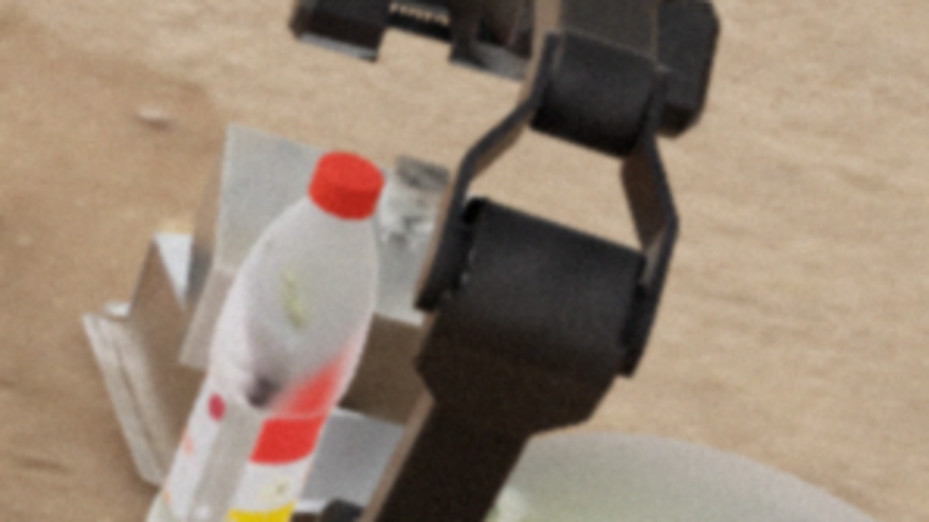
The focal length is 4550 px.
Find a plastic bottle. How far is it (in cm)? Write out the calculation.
Location: (273, 429)
Edge pixels: (203, 384), (321, 431)
Apparent size = sqrt((321 - 203)^2 + (431 - 384)^2) = 127 px
Real size ≈ 5.5 cm
Distance = focal length * real size / apparent size = 4550 * 5.5 / 127 = 197.0 cm
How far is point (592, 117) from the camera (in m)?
1.66
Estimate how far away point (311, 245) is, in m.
1.94
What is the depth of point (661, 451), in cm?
221.0
